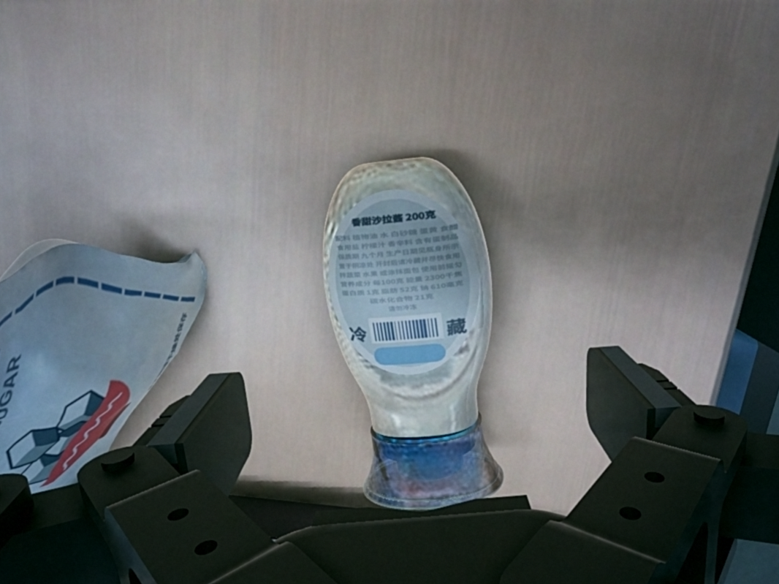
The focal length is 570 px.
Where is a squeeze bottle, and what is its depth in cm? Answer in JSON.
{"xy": [422, 287], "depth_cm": 22.6}
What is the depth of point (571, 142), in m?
0.257
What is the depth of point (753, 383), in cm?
101.3
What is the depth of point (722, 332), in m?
0.282
